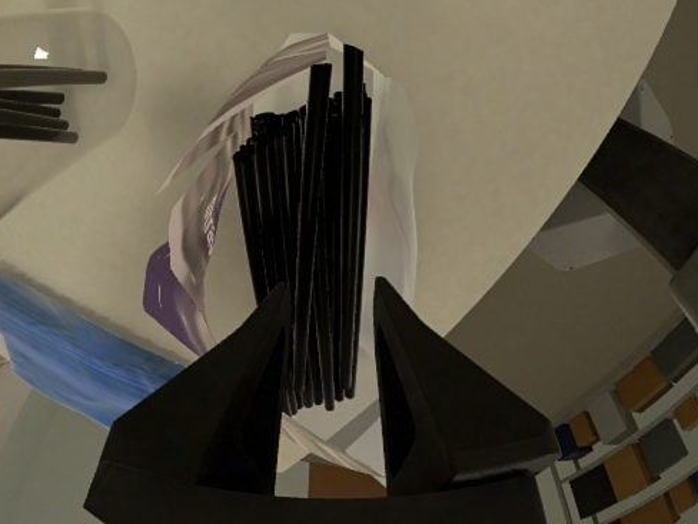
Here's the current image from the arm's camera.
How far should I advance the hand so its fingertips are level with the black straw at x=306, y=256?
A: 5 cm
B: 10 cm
A: 5 cm
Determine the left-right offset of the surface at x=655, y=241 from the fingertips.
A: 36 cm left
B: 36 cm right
B: 36 cm right
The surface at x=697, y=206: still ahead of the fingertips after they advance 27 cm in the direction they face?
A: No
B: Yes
A: No
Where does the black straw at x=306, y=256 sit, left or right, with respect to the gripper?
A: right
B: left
B: left
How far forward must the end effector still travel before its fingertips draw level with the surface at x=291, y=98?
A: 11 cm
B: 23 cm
A: 11 cm
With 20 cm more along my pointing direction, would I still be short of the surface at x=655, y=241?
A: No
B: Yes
A: No
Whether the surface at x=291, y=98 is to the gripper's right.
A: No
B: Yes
A: No
